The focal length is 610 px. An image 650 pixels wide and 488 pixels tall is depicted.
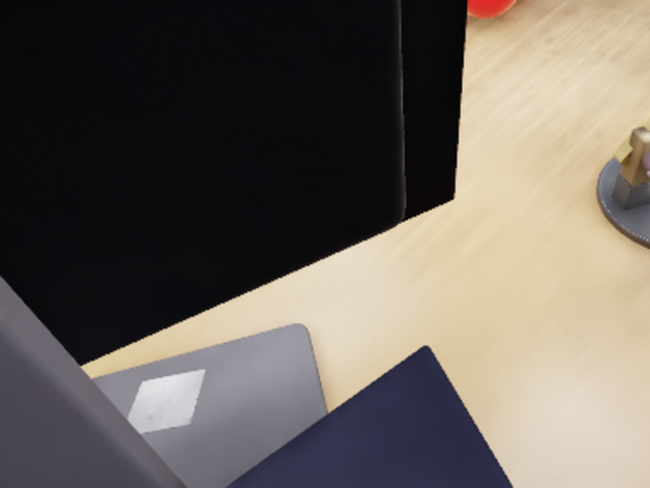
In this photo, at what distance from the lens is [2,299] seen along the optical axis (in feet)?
0.620

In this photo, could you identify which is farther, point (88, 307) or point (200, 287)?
point (200, 287)

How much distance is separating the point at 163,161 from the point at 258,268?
0.319ft

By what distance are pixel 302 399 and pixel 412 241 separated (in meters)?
0.188

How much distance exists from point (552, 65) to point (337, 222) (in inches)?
20.11

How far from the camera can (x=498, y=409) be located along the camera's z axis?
0.453 meters

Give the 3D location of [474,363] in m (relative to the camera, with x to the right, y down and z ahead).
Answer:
(0.119, 0.095, 0.481)

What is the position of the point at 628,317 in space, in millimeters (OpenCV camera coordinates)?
(246, 60, 486)

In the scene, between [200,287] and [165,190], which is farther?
[200,287]

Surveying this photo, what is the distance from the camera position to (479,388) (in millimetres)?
466

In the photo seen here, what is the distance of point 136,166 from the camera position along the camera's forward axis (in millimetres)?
257

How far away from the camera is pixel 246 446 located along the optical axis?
0.456m

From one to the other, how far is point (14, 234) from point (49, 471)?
0.325 feet

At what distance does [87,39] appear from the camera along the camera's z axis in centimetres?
21.2

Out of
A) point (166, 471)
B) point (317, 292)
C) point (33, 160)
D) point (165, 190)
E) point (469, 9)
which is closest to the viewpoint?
point (33, 160)

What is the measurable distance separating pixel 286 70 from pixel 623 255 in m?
0.398

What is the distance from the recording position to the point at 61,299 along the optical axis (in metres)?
0.293

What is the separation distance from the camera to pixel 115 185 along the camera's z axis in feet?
0.852

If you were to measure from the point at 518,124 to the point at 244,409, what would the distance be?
16.65 inches

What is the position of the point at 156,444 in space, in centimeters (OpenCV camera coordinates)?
(-12.9, 15.4, 46.9)

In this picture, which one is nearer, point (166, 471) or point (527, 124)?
point (166, 471)

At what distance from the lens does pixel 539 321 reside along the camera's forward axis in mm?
497

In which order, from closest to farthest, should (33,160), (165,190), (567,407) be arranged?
(33,160), (165,190), (567,407)
